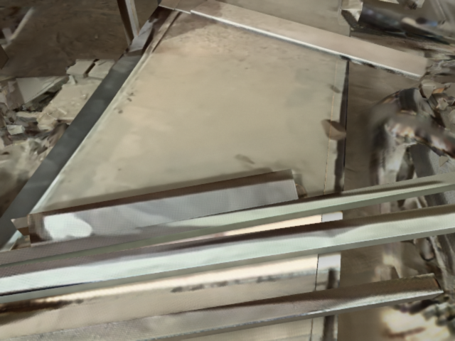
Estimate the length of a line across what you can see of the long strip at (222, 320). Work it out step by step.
Physical size: about 4.3 cm
Edges: (220, 305), (224, 333)
Size in the image = sqrt((224 - 220)^2 + (333 - 305)^2) = 28 px
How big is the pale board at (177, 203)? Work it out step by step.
Physical size: about 47.2 cm
Edges: (29, 230), (294, 183)
Size in the image = sqrt((294 - 29)^2 + (230 - 183)^2) = 269 px
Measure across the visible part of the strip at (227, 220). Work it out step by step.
Physical size: about 3.6 cm
Edges: (226, 211), (229, 230)
Size in the image = sqrt((229 - 226)^2 + (230 - 211)^2) = 19 px
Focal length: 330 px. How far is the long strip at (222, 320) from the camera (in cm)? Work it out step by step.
Depth = focal length * physical size / size in the image = 330 * 4.3 / 28 = 50.7 cm
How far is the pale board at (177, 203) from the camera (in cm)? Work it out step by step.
Depth = focal length * physical size / size in the image = 330 * 47.2 / 269 = 57.9 cm
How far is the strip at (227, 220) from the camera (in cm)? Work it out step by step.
Depth = focal length * physical size / size in the image = 330 * 3.6 / 19 = 62.5 cm
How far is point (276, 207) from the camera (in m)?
0.62
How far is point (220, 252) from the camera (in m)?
0.56
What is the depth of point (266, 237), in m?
0.58
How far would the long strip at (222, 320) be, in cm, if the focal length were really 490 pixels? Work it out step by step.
Depth = focal length * physical size / size in the image = 490 * 4.3 / 28 = 75.2 cm
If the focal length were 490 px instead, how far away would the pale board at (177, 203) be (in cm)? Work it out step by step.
Depth = focal length * physical size / size in the image = 490 * 47.2 / 269 = 86.0 cm
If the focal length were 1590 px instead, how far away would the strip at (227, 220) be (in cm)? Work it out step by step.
Depth = focal length * physical size / size in the image = 1590 * 3.6 / 19 = 301.3 cm
